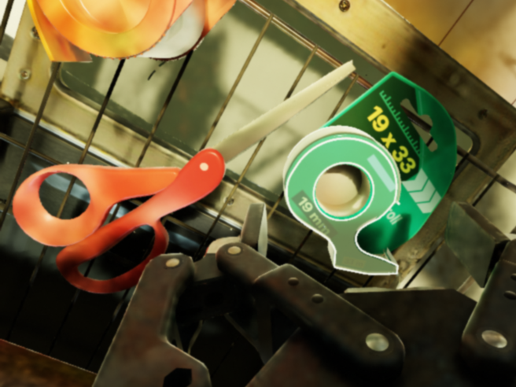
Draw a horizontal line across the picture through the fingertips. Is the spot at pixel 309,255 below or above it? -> below
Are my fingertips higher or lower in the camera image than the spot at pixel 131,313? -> higher
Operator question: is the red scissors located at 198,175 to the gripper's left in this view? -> yes
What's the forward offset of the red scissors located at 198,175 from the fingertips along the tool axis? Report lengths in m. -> 0.026 m
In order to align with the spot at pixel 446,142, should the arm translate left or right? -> right
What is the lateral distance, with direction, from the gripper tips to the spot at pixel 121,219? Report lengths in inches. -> left: 5.0 in
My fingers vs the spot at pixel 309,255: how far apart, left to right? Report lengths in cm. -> left: 1.5 cm
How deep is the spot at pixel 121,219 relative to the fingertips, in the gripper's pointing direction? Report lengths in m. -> 0.023 m
